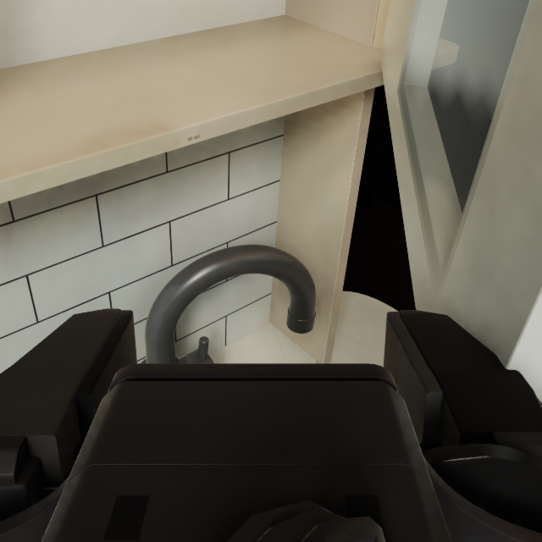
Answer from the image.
The faucet at (302, 280) — depth (millimeters)? about 424 mm
What is the distance between the tap lever at (202, 346) and the faucet at (302, 280), measured point to point (millimeters)? about 89 mm
is the spot at pixel (539, 429) nearer to camera compared to the tap lever at (202, 346) yep
Tell me the distance from the viewpoint to the spot at pixel (88, 320). [millimeters] about 118 mm
I want to know how far the spot at pixel (200, 110) is from the spot at pixel (88, 320). [millimeters] about 171 mm
